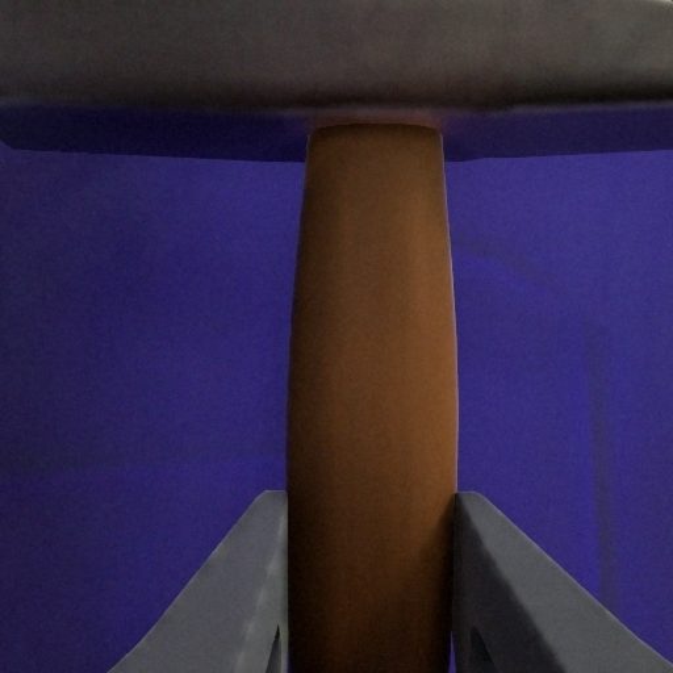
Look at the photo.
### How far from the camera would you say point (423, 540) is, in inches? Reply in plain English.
Roughly 3.1 inches.

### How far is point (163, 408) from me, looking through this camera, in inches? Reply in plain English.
It's about 5.2 inches away.

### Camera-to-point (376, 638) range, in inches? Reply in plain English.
3.0 inches from the camera.

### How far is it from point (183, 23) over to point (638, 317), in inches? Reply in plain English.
The distance is about 5.1 inches.

